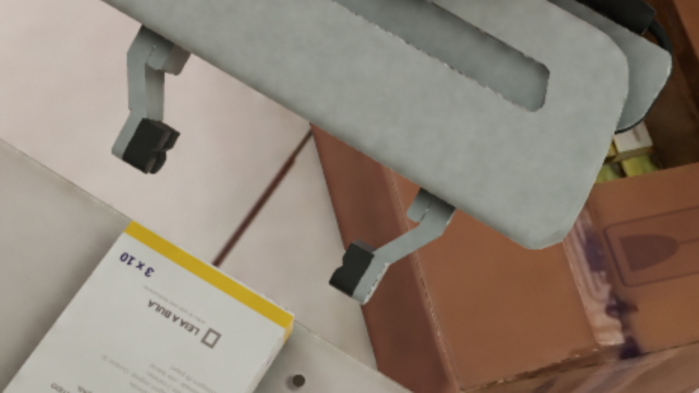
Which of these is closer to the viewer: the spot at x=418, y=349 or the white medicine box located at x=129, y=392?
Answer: The white medicine box located at x=129, y=392
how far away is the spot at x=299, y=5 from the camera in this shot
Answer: 0.350 m
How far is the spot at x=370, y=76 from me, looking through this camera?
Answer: 0.347 m
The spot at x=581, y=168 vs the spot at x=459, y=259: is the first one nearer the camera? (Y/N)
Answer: Y
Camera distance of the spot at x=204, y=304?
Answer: 0.371 m
